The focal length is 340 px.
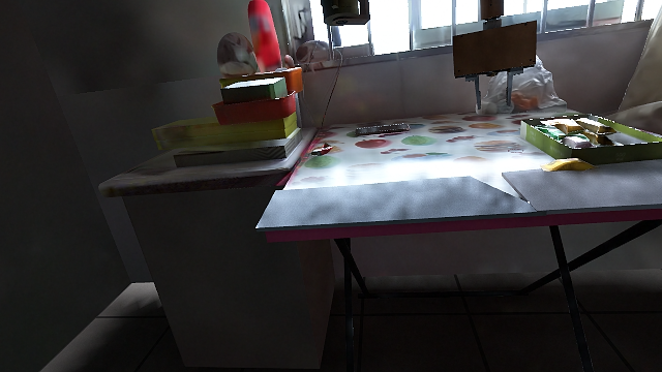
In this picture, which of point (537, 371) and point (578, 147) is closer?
point (578, 147)

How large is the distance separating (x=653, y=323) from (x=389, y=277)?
90.7cm

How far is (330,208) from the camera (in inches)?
23.02

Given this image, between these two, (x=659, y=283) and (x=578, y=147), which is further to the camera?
(x=659, y=283)

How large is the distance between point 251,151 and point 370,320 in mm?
808

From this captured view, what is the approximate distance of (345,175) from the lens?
0.739 meters

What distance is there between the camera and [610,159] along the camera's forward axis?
0.603m

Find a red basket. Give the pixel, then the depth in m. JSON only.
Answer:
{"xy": [240, 116], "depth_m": 0.934}

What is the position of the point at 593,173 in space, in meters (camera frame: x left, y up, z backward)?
(-0.440, 0.022, -0.576)

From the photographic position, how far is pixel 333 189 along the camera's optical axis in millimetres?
664

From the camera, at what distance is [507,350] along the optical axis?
111.7 centimetres

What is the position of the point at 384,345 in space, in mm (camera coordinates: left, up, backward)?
(-186, -558, -1197)

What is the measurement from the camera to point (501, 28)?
27.18 inches

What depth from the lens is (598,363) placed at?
1.037 meters

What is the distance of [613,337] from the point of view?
111.4 cm

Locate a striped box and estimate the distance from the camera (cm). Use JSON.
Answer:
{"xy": [278, 149], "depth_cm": 92.7}

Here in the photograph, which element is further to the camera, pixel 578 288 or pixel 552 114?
pixel 578 288

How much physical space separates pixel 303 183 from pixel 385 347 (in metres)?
0.774

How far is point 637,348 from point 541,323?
0.256m
